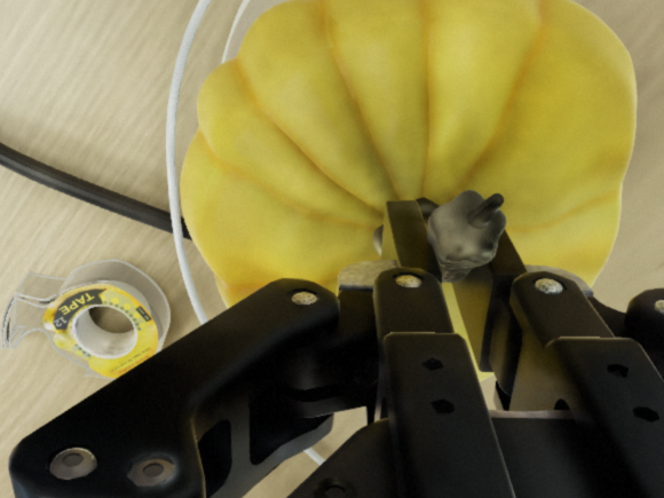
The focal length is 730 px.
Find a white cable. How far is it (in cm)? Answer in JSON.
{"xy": [174, 93], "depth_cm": 27.4}
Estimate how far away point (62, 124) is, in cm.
31.2
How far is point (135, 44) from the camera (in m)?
0.296
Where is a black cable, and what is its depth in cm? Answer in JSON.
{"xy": [143, 214], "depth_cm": 30.7}
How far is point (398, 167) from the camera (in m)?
0.178
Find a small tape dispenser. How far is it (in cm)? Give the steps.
Pixel: (103, 282)
Endpoints: (15, 289), (164, 337)
Size in pixels = √((164 − 15)² + (337 − 289)²) = 157 px
Physical size ≈ 7.0 cm
Distance = focal length × physical size ÷ size in pixels = 730 × 7.0 ÷ 157 = 32.5 cm
